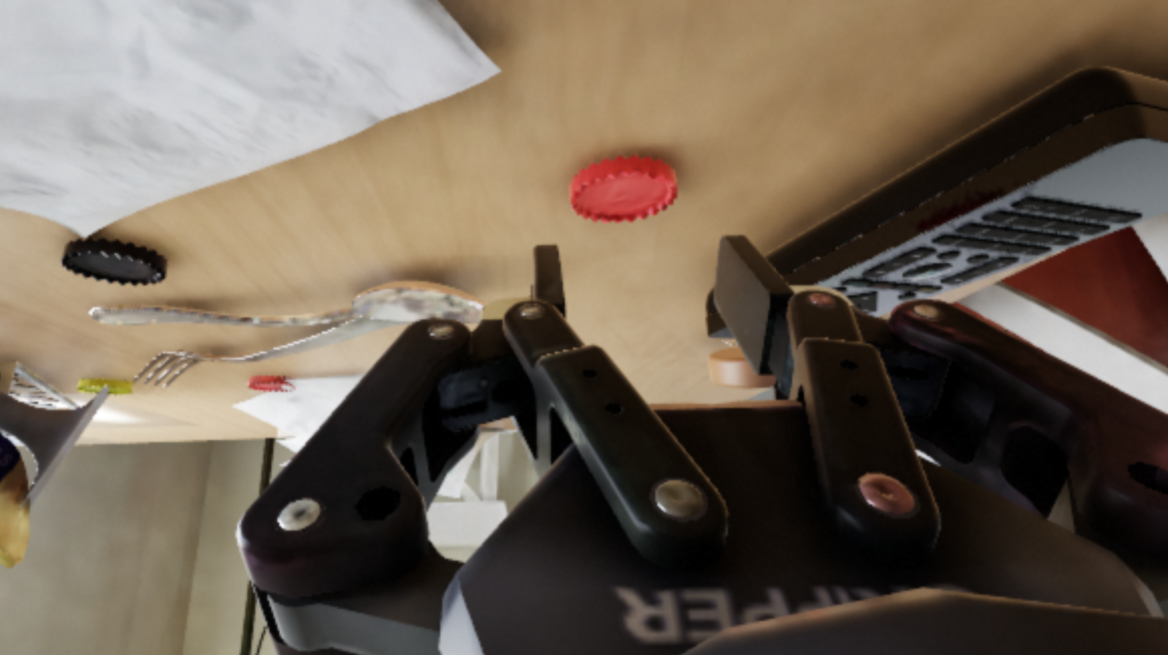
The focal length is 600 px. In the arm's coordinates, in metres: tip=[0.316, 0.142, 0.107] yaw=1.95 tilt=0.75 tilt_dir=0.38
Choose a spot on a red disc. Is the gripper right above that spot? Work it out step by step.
Red disc: at (592, 195)
Going straight down, the gripper lands at: (627, 190)
Error right in the picture ≈ -0.010 m
Error up in the picture ≈ -0.003 m
Picture right, in the arm's axes = (cos(yaw), sin(yaw)) = (cos(1.95), sin(1.95)) = (-0.370, 0.929)
Picture up, in the arm's axes = (-sin(yaw), cos(yaw)) = (-0.929, -0.370)
Move = error right · picture right + error up · picture up = -0.010 · (-0.370, 0.929) + (-0.003) · (-0.929, -0.370) = (0.006, -0.008) m
New position = tip + move = (0.316, 0.142) + (0.006, -0.008) = (0.322, 0.134) m
Distance to move = √(0.006² + (-0.008)²) = 0.010 m
Lined up (within 0.02 m)? 0.010 < 0.02, so yes
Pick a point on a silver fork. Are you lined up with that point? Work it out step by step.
Silver fork: at (330, 336)
Going straight down, the gripper lands at: (627, 190)
Error right in the picture ≈ -0.135 m
Error up in the picture ≈ -0.141 m
Picture right, in the arm's axes = (cos(yaw), sin(yaw)) = (cos(1.95), sin(1.95)) = (-0.370, 0.929)
Picture up, in the arm's axes = (-sin(yaw), cos(yaw)) = (-0.929, -0.370)
Move = error right · picture right + error up · picture up = -0.135 · (-0.370, 0.929) + (-0.141) · (-0.929, -0.370) = (0.181, -0.073) m
New position = tip + move = (0.316, 0.142) + (0.181, -0.073) = (0.497, 0.069) m
Distance to move = √(0.181² + (-0.073)²) = 0.195 m
Lined up (within 0.02 m)? 0.195 ≥ 0.02, so no
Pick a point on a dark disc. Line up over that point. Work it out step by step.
Dark disc: at (139, 264)
Going straight down, the gripper lands at: (627, 190)
Error right in the picture ≈ -0.172 m
Error up in the picture ≈ -0.040 m
Picture right, in the arm's axes = (cos(yaw), sin(yaw)) = (cos(1.95), sin(1.95)) = (-0.370, 0.929)
Picture up, in the arm's axes = (-sin(yaw), cos(yaw)) = (-0.929, -0.370)
Move = error right · picture right + error up · picture up = -0.172 · (-0.370, 0.929) + (-0.040) · (-0.929, -0.370) = (0.101, -0.145) m
New position = tip + move = (0.316, 0.142) + (0.101, -0.145) = (0.417, -0.003) m
Distance to move = √(0.101² + (-0.145)²) = 0.177 m
Lined up already (within 0.02 m)? 0.177 ≥ 0.02, so no
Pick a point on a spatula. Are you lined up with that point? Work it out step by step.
Spatula: at (37, 432)
Going straight down, the gripper lands at: (627, 190)
Error right in the picture ≈ -0.305 m
Error up in the picture ≈ -0.173 m
Picture right, in the arm's axes = (cos(yaw), sin(yaw)) = (cos(1.95), sin(1.95)) = (-0.370, 0.929)
Picture up, in the arm's axes = (-sin(yaw), cos(yaw)) = (-0.929, -0.370)
Move = error right · picture right + error up · picture up = -0.305 · (-0.370, 0.929) + (-0.173) · (-0.929, -0.370) = (0.274, -0.219) m
New position = tip + move = (0.316, 0.142) + (0.274, -0.219) = (0.590, -0.077) m
Distance to move = √(0.274² + (-0.219)²) = 0.351 m
Lined up (within 0.02 m)? 0.351 ≥ 0.02, so no
